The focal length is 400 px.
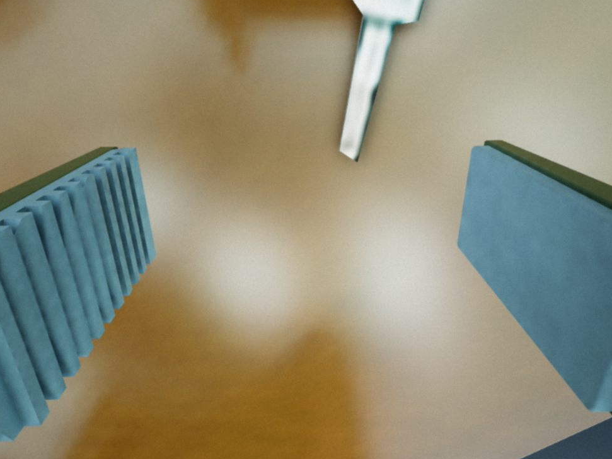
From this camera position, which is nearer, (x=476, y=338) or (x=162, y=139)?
(x=162, y=139)

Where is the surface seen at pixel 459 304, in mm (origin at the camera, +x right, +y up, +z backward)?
(83, -41, -218)

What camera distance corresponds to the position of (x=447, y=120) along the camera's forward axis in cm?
15.9

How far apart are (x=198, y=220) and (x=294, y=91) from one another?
0.07 meters

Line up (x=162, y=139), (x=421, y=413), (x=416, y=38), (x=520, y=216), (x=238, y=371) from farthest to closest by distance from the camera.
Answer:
(x=421, y=413)
(x=238, y=371)
(x=162, y=139)
(x=416, y=38)
(x=520, y=216)

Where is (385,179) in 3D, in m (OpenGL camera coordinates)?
(0.034, 0.022, -0.174)

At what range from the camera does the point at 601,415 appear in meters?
0.28

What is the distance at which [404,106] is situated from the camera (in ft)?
0.51

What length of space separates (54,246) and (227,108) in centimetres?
11.4

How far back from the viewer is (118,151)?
3.03 inches

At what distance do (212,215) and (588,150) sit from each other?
16.4 cm

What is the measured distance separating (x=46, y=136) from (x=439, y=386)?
25.5 cm

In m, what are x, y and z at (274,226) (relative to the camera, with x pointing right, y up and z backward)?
(-0.015, 0.002, -0.187)

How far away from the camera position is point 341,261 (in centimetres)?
20.0

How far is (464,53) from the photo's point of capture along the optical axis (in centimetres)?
14.5

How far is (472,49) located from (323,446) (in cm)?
28.0

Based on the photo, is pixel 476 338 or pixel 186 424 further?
pixel 186 424

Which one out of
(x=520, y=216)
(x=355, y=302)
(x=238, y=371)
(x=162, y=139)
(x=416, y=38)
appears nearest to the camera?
(x=520, y=216)

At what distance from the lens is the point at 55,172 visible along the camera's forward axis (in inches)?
2.52

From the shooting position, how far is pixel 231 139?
163 mm

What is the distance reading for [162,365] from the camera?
24.5cm

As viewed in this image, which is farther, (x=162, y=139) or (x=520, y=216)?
(x=162, y=139)

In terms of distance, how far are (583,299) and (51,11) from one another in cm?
16.9
